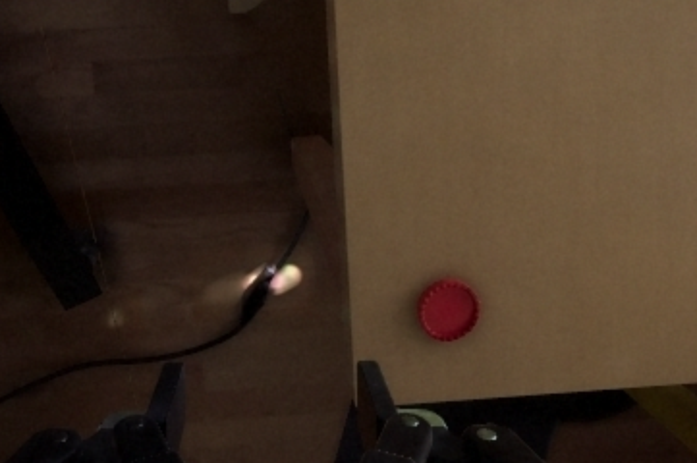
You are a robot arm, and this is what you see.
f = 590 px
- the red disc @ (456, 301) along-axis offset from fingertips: 107 mm
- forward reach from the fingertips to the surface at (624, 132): 108 mm
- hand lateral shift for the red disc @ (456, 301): 99 mm right
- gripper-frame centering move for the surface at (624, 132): 183 mm right; 82 mm up
